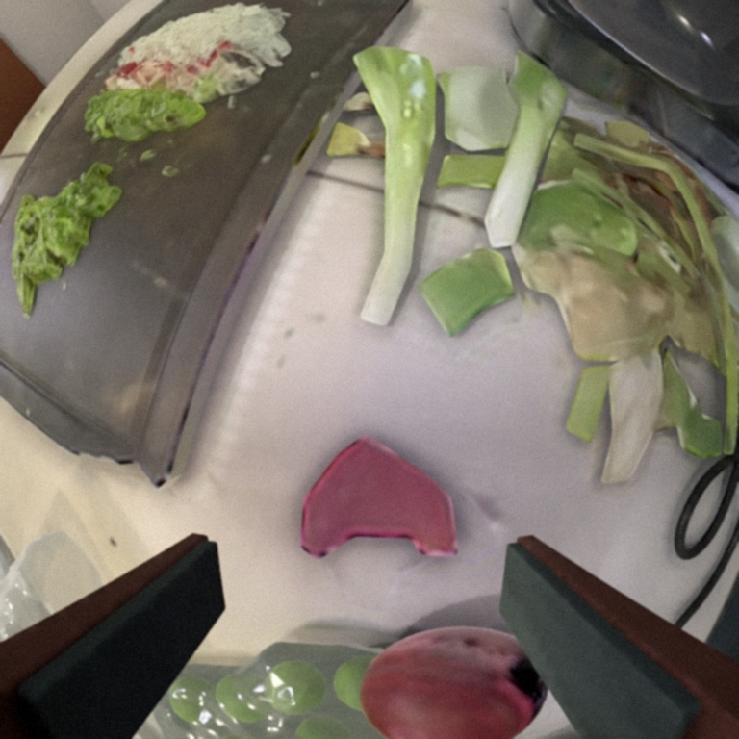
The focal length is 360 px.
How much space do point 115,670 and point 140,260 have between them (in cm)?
13.9

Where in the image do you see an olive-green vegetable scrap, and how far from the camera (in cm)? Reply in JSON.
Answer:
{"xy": [633, 133], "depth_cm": 12.3}

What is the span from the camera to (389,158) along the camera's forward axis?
128 mm

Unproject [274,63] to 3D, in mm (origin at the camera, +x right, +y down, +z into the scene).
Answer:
(-47, -150, 128)

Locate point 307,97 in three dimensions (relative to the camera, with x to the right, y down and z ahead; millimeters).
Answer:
(-28, -122, 128)

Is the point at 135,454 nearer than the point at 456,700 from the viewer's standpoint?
No

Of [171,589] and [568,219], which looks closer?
[171,589]

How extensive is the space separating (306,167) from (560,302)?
0.118 metres

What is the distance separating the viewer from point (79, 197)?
114 mm

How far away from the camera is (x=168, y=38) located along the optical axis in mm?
118

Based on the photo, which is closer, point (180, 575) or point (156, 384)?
point (180, 575)

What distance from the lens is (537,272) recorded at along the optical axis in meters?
0.128

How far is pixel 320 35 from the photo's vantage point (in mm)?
133

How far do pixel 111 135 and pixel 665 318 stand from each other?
0.960ft

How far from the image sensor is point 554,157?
13.4 centimetres

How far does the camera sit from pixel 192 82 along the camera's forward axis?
12.5 cm

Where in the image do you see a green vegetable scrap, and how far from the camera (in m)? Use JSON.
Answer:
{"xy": [589, 396], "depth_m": 0.125}

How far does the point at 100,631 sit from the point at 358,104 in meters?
0.191

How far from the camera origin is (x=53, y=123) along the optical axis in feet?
0.436
